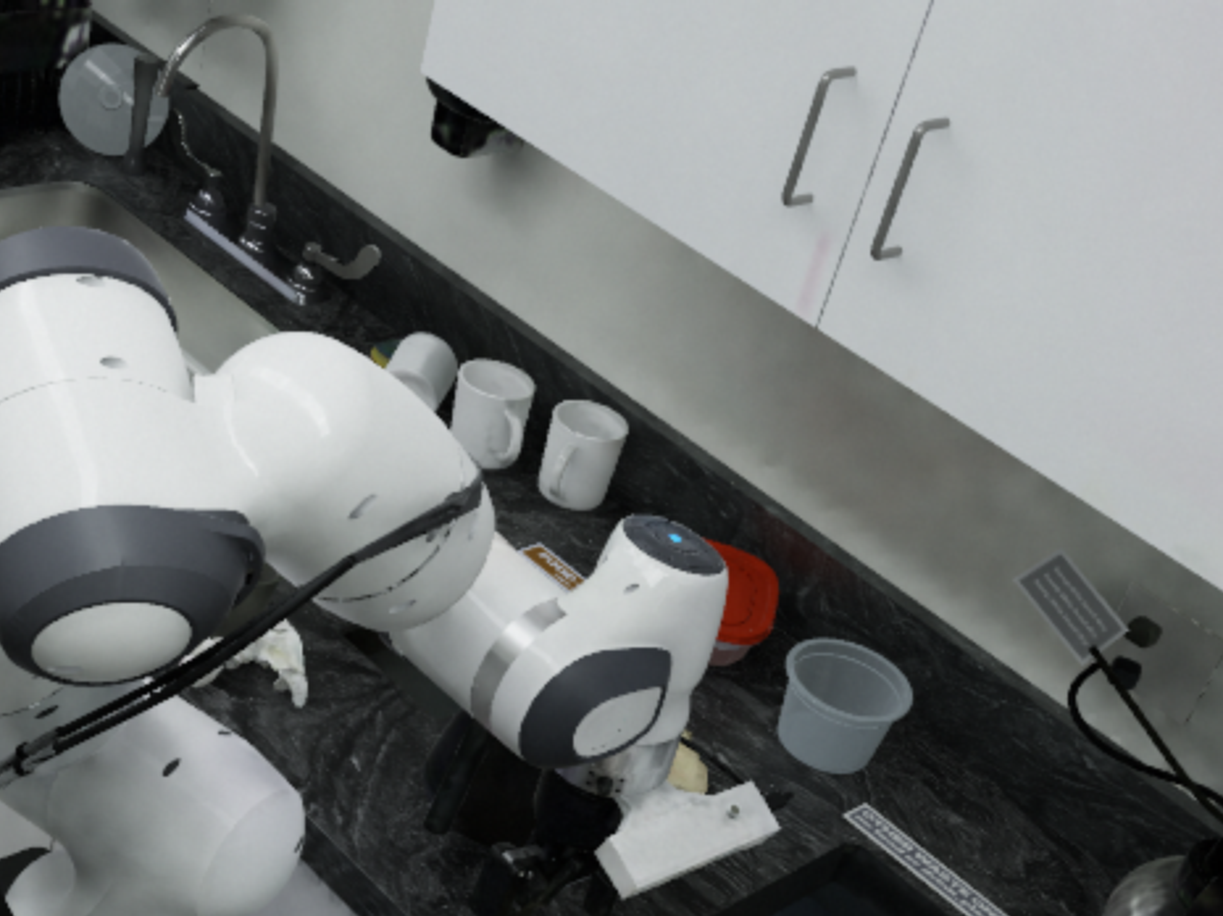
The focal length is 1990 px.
Q1. Any idea how far the clear plastic tub at column 832, row 701 is from the white mug at column 487, row 419 in feet? Tell me briefly.
A1. About 1.5 feet, straight-line.

Q2. Do you know how wide the clear plastic tub at column 832, row 701 is in feet? Tell me briefly.
A2. Around 0.4 feet, I'd say.

Q3. what depth is the white mug at column 487, row 419 at
Use feet. Tell me briefly.
A3. 6.7 feet, roughly.

Q4. From this vantage point, how far off is the clear plastic tub at column 832, row 701 in feet? Tell me briefly.
A4. Around 6.1 feet.

